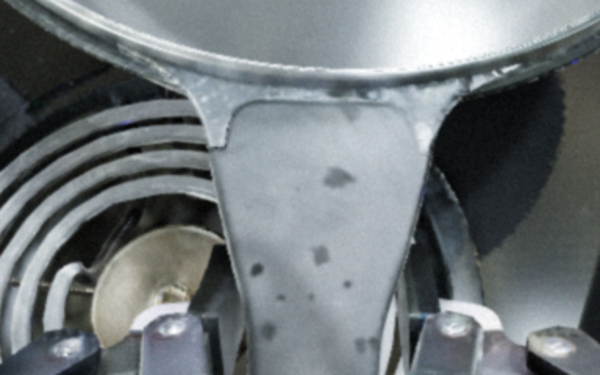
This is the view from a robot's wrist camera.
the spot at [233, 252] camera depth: 5.9 inches
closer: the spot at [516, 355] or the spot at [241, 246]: The spot at [516, 355]
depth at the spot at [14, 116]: 11.6 inches
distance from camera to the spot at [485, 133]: 11.1 inches
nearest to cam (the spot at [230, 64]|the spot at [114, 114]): The spot at [230, 64]
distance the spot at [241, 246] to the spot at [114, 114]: 6.0 inches
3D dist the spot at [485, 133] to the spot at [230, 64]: 6.0 inches
